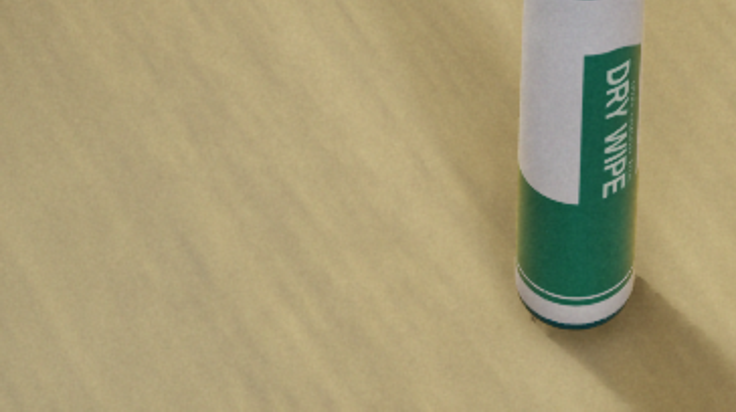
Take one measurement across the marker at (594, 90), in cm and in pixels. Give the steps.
True size ≈ 1.8 cm
Edges: (520, 87), (642, 92)
Size in the image = √((642 − 520)² + (92 − 87)²) = 122 px
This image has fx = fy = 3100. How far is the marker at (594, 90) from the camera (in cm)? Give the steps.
Distance = focal length × true size ÷ size in the image = 3100 × 1.8 ÷ 122 = 45.7 cm
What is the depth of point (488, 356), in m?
0.484
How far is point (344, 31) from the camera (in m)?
0.527
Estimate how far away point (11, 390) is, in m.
0.479
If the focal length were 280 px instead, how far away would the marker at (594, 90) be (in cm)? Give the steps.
Distance = focal length × true size ÷ size in the image = 280 × 1.8 ÷ 122 = 4.1 cm
